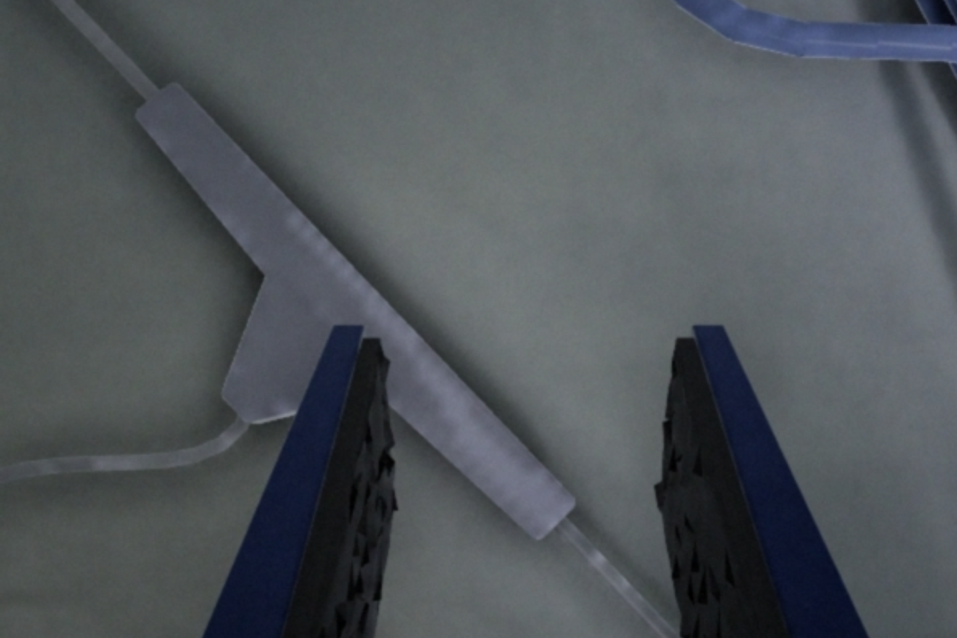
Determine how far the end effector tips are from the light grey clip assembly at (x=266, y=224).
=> About 6.4 cm.
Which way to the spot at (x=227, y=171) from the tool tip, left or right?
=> Left.
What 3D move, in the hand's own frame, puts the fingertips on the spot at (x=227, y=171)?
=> 4.9 cm left, then 1.2 cm up, then 5.3 cm forward.
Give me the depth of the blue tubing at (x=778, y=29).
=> About 14.4 cm.
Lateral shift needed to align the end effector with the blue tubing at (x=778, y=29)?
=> 3.8 cm right.
